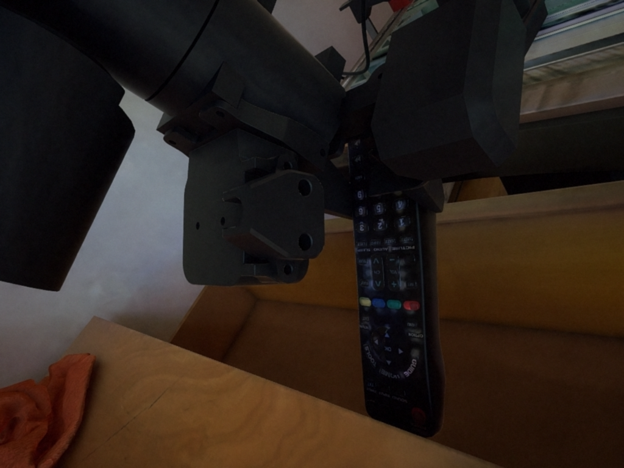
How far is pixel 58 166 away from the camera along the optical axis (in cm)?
9.7

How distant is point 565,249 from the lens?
0.280m

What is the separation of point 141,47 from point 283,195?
2.56 inches

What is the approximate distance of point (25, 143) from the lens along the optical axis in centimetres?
9.0

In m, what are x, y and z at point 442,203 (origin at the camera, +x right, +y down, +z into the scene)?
(0.075, -0.017, 0.217)

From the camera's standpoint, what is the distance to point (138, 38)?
0.385 feet

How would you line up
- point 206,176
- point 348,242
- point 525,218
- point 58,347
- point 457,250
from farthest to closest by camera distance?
point 58,347, point 348,242, point 457,250, point 525,218, point 206,176

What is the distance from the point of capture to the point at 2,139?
0.087 meters

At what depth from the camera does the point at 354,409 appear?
1.484 feet

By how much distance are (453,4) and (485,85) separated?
0.127 ft

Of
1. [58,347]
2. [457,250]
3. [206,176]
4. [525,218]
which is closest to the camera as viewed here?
[206,176]

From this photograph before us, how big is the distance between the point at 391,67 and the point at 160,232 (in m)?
0.674

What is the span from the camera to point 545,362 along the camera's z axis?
359 millimetres

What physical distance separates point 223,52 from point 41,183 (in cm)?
7.0

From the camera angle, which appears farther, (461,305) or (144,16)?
(461,305)

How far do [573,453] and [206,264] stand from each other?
1.109 ft

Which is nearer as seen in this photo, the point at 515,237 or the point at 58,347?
the point at 515,237

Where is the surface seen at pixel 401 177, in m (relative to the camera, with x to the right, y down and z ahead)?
(0.037, -0.023, 0.156)

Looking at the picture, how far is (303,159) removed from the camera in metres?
0.147

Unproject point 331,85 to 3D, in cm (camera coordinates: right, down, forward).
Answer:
(0.8, -6.3, 16.1)

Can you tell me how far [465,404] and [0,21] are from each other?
42.9 cm

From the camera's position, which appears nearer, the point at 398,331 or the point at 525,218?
the point at 398,331

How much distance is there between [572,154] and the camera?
0.337m
